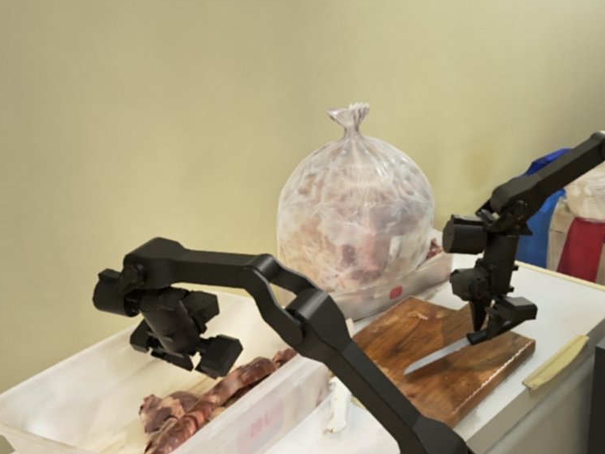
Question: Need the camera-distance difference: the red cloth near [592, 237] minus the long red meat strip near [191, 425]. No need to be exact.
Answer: 0.6 metres.

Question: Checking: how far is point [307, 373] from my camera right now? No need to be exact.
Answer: 1.2 metres.

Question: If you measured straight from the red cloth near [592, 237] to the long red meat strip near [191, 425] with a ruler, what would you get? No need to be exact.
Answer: 1.1 metres.

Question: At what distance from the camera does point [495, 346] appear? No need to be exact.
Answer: 1.3 metres.

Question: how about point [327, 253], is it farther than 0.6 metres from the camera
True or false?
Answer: True.

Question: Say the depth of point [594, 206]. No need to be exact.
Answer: 1.8 metres.

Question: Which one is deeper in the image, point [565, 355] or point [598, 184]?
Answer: Point [598, 184].

